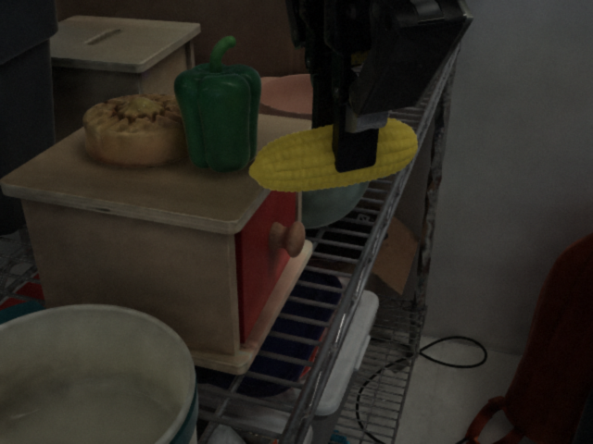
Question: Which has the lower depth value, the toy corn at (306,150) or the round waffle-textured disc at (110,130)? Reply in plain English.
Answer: It looks like the toy corn is nearer.

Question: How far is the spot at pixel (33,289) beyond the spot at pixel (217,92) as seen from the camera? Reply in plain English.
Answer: It's 14.0 inches farther away.

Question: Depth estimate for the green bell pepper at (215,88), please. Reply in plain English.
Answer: 14.0 inches.

